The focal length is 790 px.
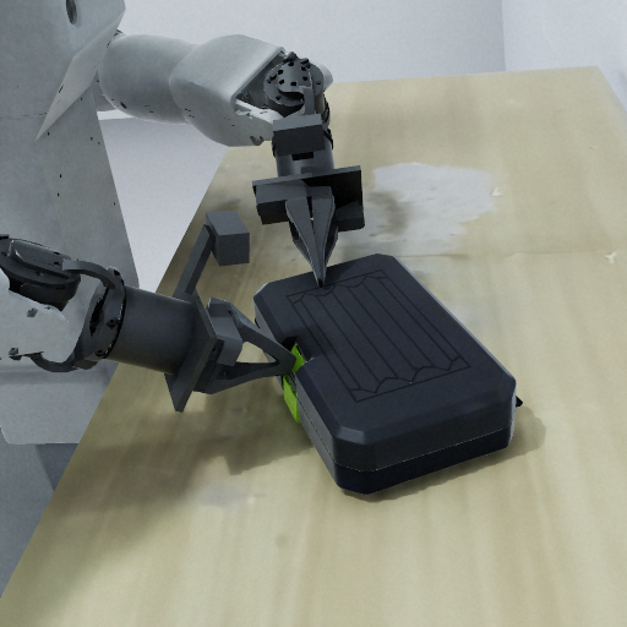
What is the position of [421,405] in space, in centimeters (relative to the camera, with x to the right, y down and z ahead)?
(7.9, 6.7, 57.6)

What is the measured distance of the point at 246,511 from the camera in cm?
59.4

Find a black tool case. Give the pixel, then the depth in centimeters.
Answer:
(405, 358), 62.4 centimeters

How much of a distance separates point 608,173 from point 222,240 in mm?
651

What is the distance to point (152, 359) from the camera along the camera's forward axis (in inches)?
22.73

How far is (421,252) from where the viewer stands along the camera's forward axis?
0.89m

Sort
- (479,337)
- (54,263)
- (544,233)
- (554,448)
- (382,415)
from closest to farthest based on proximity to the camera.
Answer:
1. (54,263)
2. (382,415)
3. (554,448)
4. (479,337)
5. (544,233)

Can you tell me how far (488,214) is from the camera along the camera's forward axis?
95.3 centimetres

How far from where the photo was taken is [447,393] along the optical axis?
0.58 meters

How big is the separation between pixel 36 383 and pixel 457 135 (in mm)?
683

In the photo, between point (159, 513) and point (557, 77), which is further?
point (557, 77)

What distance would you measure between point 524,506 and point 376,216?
1.595 feet

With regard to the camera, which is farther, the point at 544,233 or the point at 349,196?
the point at 544,233

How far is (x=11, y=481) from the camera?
1.09m

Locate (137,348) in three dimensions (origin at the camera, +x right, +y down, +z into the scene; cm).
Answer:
(-12.6, 2.5, 56.8)

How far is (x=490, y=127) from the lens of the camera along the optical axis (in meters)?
1.18

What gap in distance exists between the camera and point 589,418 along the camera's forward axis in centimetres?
64.3

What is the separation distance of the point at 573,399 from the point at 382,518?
0.668 feet
